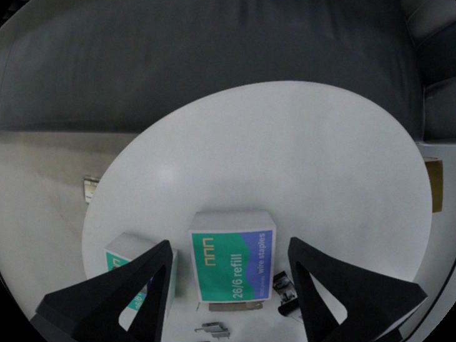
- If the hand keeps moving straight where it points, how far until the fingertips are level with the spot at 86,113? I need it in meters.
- 0.17m
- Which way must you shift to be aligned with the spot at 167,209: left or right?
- left
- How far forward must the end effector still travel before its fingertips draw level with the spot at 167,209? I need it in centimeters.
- 4cm
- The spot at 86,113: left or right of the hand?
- left
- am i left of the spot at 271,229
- yes
